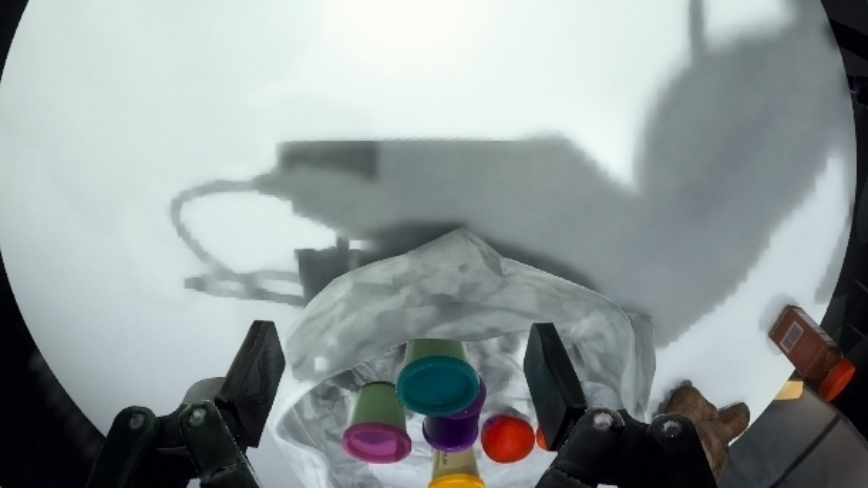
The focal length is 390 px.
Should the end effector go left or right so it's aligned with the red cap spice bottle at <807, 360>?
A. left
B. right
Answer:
B. right
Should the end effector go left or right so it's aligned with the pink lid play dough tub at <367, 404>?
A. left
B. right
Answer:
A. left
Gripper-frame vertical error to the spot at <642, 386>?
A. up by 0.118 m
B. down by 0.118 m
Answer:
B. down by 0.118 m
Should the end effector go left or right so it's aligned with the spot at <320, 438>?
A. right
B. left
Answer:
B. left
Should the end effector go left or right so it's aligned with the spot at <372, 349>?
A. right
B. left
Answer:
B. left
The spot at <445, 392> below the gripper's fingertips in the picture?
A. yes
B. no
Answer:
A. yes
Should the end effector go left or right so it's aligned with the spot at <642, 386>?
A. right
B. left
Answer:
A. right
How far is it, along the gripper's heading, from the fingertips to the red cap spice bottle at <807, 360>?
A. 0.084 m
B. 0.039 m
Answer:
B. 0.039 m
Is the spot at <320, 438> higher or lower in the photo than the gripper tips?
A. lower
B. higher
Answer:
A. lower
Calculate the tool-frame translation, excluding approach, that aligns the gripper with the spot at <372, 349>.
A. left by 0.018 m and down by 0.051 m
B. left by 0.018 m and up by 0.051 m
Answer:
A. left by 0.018 m and down by 0.051 m
